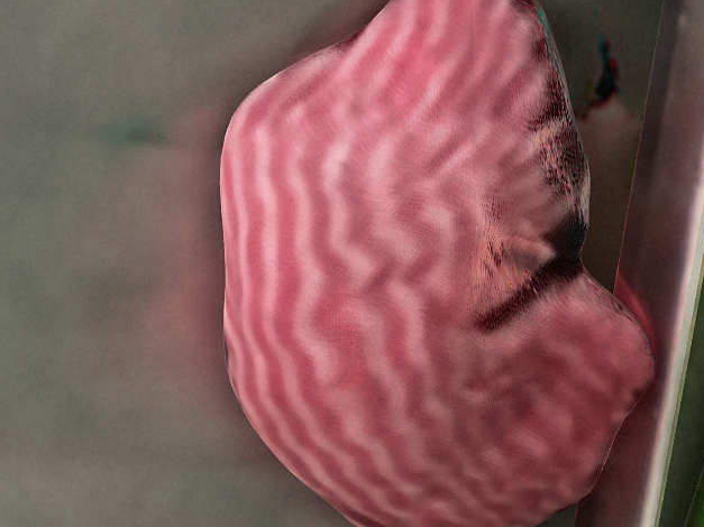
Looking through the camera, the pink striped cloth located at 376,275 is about 21.9 centimetres away.
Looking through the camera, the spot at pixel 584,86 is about 27.5 centimetres away.
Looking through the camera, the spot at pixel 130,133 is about 23.7 centimetres away.
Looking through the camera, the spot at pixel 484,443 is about 23.6 centimetres away.
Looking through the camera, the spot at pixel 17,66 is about 22.6 centimetres away.
